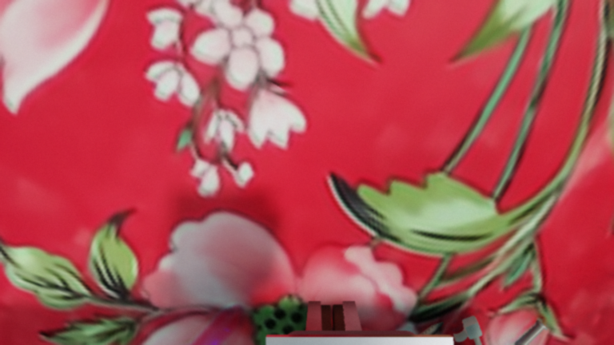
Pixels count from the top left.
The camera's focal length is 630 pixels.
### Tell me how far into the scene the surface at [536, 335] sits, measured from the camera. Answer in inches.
Close to 7.7 in.

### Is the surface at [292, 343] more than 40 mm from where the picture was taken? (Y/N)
Y.

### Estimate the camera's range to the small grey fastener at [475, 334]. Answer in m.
Around 0.193 m.

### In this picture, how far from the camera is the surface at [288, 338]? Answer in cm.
Roughly 9.1 cm from the viewpoint.

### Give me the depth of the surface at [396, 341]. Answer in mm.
Approximately 91 mm.

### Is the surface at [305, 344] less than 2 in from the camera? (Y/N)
N.

